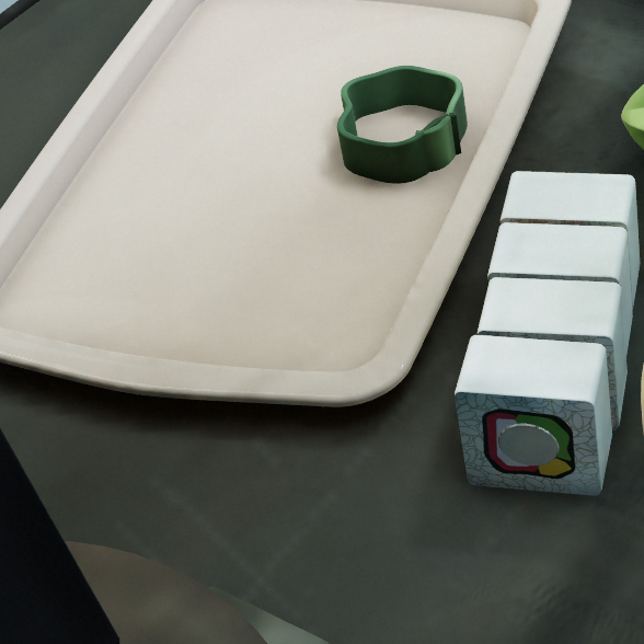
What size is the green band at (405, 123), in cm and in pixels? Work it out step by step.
True size ≈ 4.3 cm
Opposite edges: (338, 132), (466, 115)
Size in the image = √((466 - 338)² + (132 - 115)²) = 129 px
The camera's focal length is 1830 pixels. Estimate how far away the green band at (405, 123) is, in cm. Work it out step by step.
Distance from the camera = focal length · true size / size in the image = 1830 · 4.3 / 129 = 61.0 cm
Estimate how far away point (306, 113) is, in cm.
61.6
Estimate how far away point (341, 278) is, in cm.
55.2
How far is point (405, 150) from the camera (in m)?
0.576
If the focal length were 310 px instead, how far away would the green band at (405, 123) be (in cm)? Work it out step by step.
Distance from the camera = focal length · true size / size in the image = 310 · 4.3 / 129 = 10.3 cm
